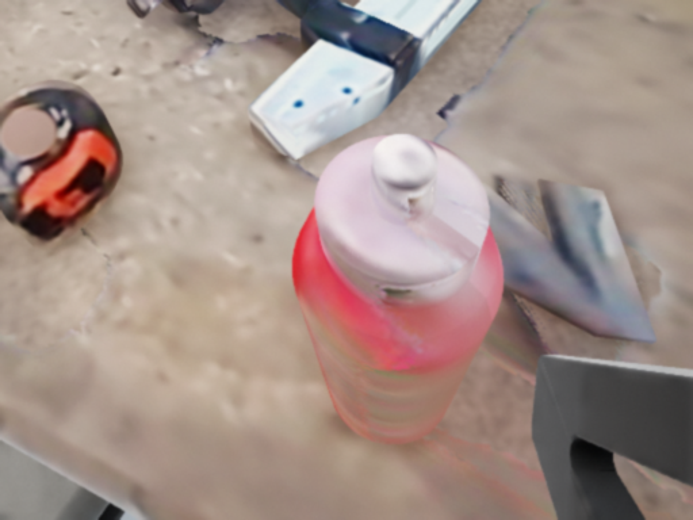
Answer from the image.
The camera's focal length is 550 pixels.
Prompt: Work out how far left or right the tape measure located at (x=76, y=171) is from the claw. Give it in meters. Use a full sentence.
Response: Measured left/right from the fingertips, the tape measure located at (x=76, y=171) sits 0.129m to the left.

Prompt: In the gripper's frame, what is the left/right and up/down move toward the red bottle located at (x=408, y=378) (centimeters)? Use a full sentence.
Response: In the tool frame, pointing the fingers straight at the red bottle located at (x=408, y=378) calls for a shift of 3.2cm to the right and 3.0cm down.

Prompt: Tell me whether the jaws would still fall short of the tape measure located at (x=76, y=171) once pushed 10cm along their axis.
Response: Yes

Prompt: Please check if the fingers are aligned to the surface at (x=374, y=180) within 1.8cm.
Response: No

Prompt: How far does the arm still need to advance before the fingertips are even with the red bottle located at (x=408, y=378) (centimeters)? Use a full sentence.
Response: The gripper's remaining advance to be level with the red bottle located at (x=408, y=378) is 6.4cm.

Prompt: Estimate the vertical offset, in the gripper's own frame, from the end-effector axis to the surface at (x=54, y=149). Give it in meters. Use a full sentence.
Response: The up/down offset of the surface at (x=54, y=149) from the tool axis, in the end effector's frame, is 0.024m up.

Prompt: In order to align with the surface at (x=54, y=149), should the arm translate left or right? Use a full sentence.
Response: The surface at (x=54, y=149) lies to the gripper's left.

